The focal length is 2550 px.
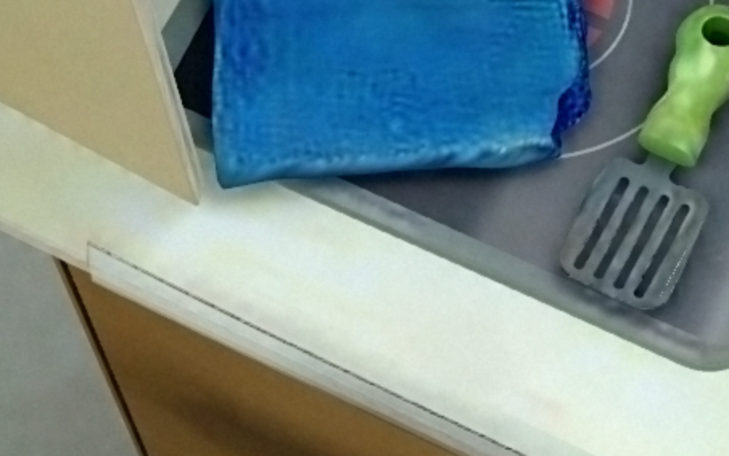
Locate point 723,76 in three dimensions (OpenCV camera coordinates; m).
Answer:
(0.101, -0.042, 0.712)

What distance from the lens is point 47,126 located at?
74.1 centimetres

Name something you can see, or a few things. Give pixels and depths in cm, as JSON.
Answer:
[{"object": "blue cloth", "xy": [477, 34], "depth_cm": 73.3}, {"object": "green handled spatula", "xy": [676, 144], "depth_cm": 70.8}]

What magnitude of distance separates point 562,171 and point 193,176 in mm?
105

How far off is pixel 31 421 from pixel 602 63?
0.75 metres

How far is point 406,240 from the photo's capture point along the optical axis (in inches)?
28.43

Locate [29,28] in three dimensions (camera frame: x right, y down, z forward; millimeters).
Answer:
(-88, -52, 668)

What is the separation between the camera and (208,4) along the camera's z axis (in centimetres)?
75.0

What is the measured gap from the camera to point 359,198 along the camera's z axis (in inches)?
28.49

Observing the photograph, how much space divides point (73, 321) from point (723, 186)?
77.8 centimetres

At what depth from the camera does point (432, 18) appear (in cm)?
73.6

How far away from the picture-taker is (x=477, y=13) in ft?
2.41

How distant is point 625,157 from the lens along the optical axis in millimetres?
725

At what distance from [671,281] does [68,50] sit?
0.582 ft

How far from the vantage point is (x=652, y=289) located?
703mm
